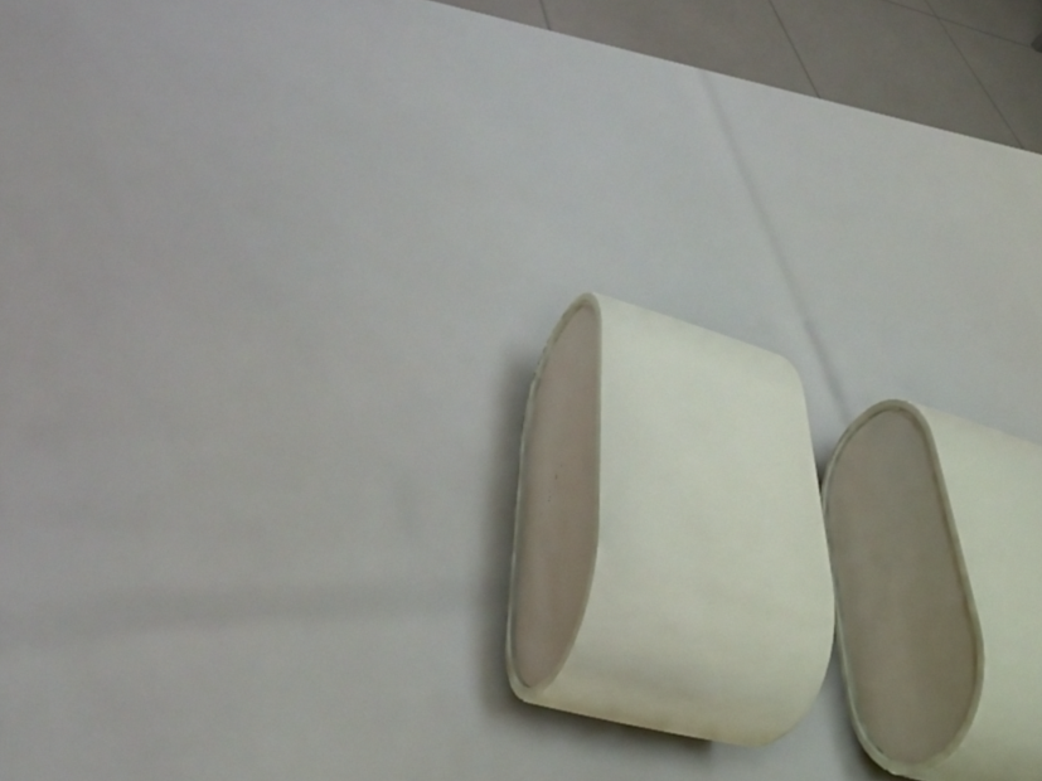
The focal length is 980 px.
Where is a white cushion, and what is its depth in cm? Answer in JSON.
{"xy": [659, 559], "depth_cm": 14.6}
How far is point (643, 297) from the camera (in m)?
0.240
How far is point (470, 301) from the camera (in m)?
0.215
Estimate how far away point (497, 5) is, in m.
1.680
